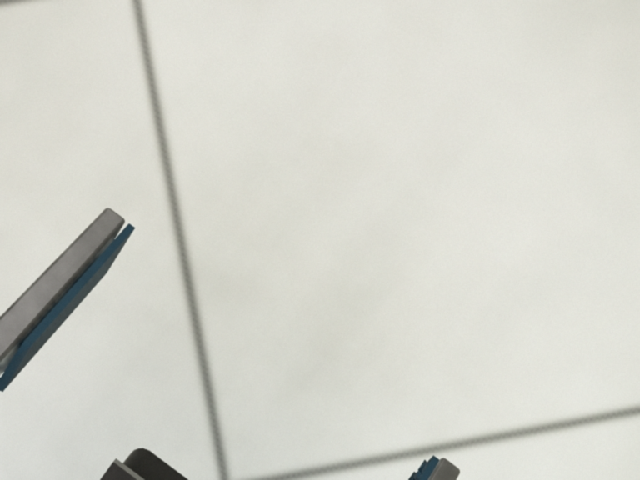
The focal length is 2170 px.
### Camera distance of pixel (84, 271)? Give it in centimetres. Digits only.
54.3

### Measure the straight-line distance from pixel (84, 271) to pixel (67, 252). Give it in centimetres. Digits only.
0.8

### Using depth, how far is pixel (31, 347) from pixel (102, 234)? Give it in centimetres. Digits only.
4.2

